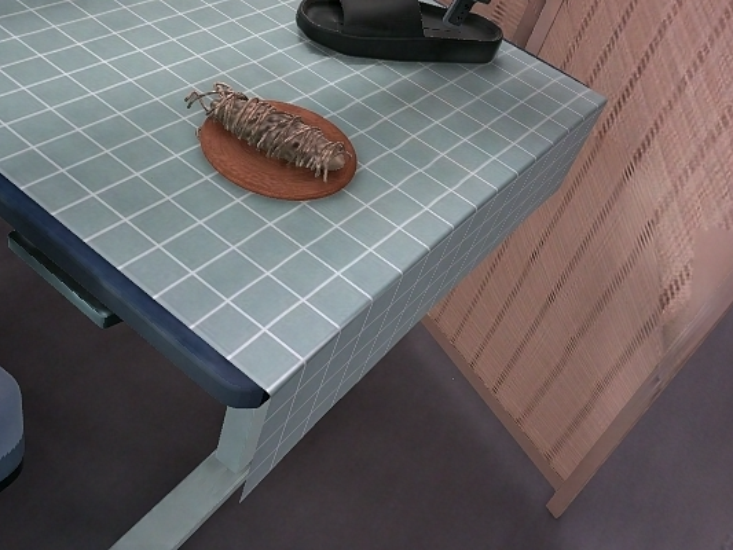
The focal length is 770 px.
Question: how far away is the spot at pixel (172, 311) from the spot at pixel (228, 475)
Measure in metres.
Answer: approx. 0.789 m

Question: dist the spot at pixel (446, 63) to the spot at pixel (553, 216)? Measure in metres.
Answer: approx. 0.418 m

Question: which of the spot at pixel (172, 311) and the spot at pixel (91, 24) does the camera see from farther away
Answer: the spot at pixel (91, 24)

